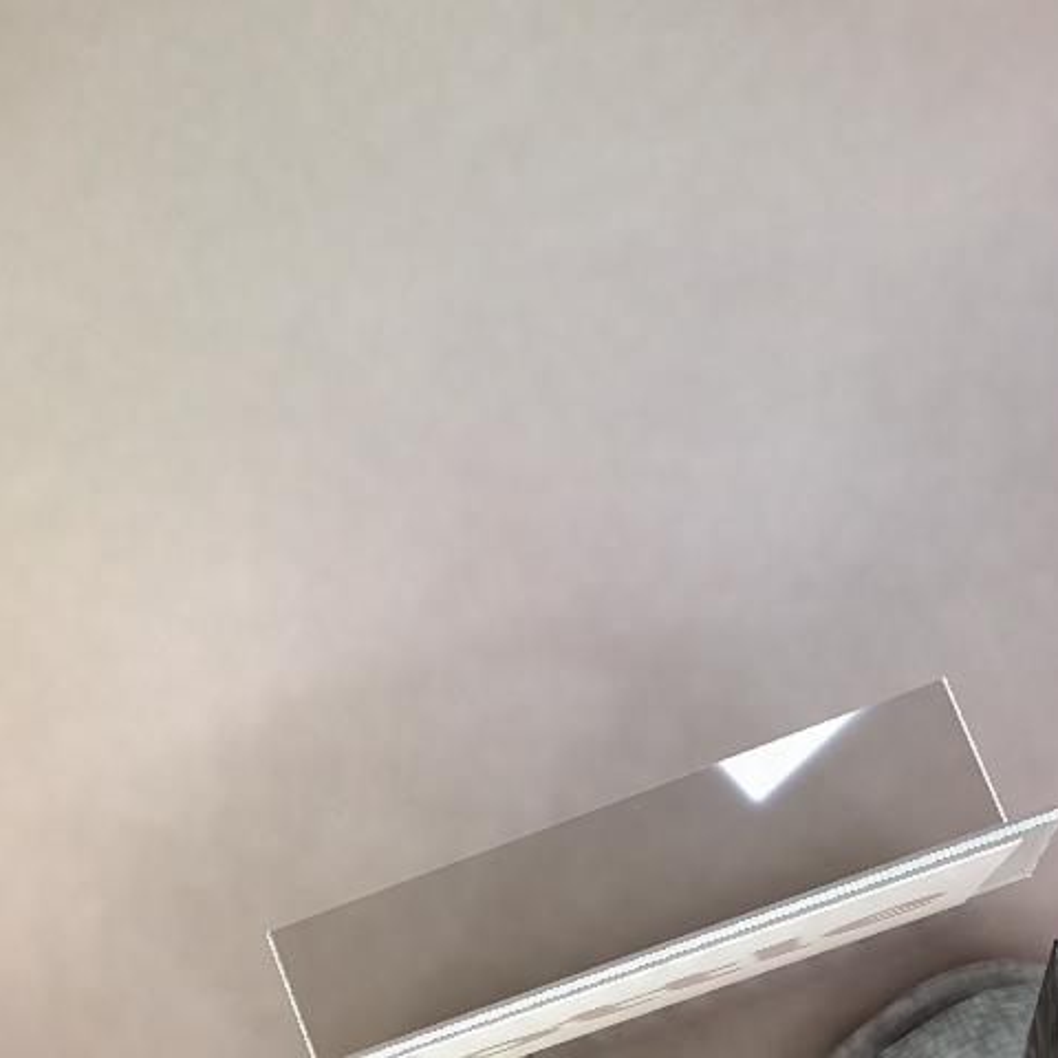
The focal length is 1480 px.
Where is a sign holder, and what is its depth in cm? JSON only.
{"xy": [430, 944], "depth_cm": 24.9}
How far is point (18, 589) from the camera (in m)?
0.268
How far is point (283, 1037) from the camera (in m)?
0.255
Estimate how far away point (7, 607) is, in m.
0.268
